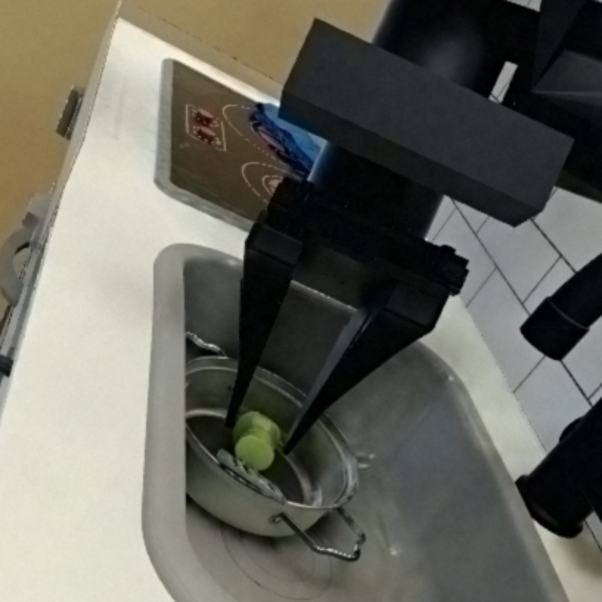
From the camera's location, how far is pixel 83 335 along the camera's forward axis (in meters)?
0.303

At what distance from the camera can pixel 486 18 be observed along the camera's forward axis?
0.346 m

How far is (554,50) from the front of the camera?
330 mm

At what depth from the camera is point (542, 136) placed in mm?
267

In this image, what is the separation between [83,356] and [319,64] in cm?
12.9

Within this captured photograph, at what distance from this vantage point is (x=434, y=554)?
0.380m

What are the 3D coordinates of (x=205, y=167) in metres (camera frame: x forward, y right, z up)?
(0.516, -0.060, 0.082)

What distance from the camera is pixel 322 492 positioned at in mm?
402

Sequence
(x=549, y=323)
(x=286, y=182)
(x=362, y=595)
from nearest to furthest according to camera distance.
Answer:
(x=549, y=323), (x=286, y=182), (x=362, y=595)

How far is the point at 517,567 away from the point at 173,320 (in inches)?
6.95

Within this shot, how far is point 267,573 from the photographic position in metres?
0.343

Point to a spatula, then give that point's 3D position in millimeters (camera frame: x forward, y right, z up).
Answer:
(257, 444), at (367, -20, -66)

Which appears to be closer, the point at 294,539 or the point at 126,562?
the point at 126,562

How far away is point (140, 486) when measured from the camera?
0.251 m

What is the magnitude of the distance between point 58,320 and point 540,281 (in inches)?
12.39

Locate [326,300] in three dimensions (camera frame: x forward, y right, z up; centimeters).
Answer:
(43.7, 1.3, 0.0)

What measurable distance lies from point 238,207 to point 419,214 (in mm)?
172

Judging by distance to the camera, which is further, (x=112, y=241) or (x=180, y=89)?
(x=180, y=89)
